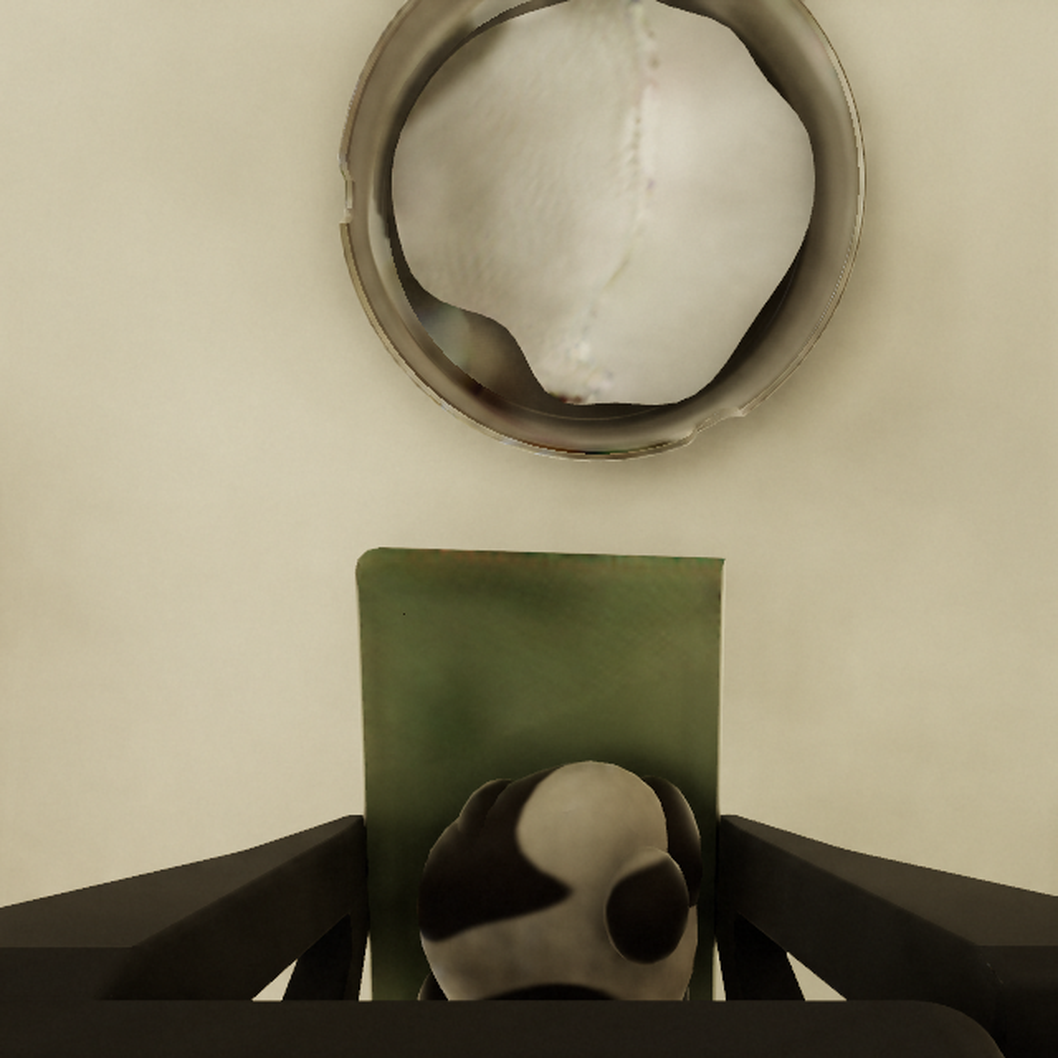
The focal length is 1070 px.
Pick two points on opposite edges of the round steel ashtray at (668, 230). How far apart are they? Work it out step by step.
Actual size ≈ 8.2 cm
Endpoints: (339, 230), (862, 230)
Apparent size = 862 - 339 = 523 px
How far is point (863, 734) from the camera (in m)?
0.217
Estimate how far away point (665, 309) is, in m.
0.190
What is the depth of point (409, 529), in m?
0.208
